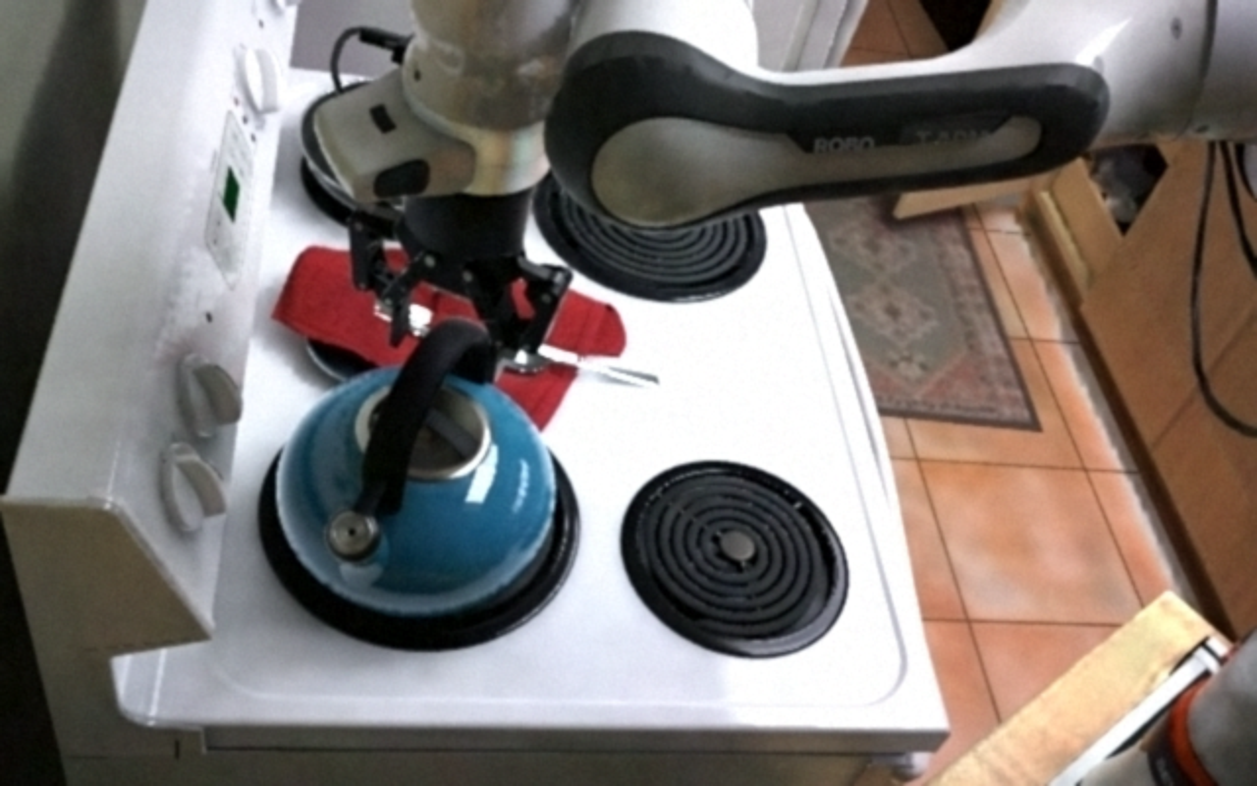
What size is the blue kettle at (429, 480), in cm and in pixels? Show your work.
Actual size ≈ 19.2 cm
Endpoints: (302, 561), (529, 418)
Size in pixels = sqrt((529 - 302)^2 + (561 - 418)^2) = 268 px
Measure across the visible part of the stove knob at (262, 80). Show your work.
Actual size ≈ 5.2 cm
Endpoints: (256, 49), (269, 113)
Size in pixels = sqrt((269 - 256)^2 + (113 - 49)^2) = 65 px
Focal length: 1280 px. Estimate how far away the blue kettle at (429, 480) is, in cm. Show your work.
Depth = focal length * actual size / size in pixels = 1280 * 19.2 / 268 = 91.7 cm
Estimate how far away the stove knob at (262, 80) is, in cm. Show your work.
Depth = focal length * actual size / size in pixels = 1280 * 5.2 / 65 = 102.4 cm
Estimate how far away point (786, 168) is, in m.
0.59
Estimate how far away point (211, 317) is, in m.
0.85
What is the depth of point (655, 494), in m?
1.06
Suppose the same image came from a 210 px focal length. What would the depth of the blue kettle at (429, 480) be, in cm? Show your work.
Depth = focal length * actual size / size in pixels = 210 * 19.2 / 268 = 15.0 cm
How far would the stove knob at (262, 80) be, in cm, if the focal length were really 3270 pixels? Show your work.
Depth = focal length * actual size / size in pixels = 3270 * 5.2 / 65 = 261.6 cm
